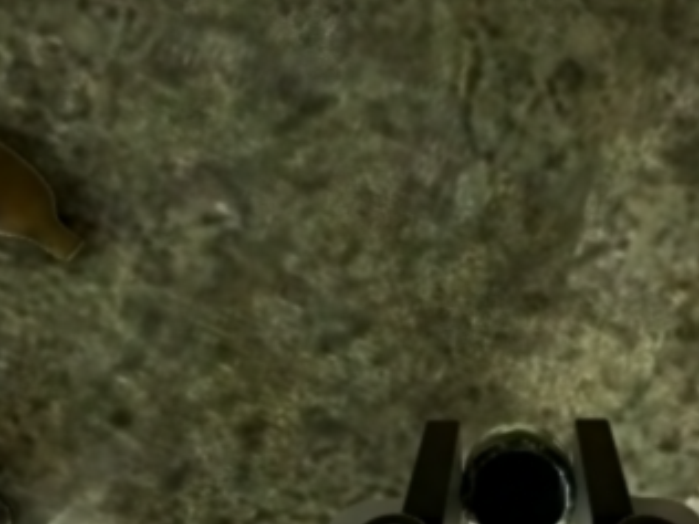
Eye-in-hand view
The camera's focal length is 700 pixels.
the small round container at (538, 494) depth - 14.5 cm
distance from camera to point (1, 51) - 27.2 cm
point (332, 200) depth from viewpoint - 25.4 cm
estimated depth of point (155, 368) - 27.2 cm
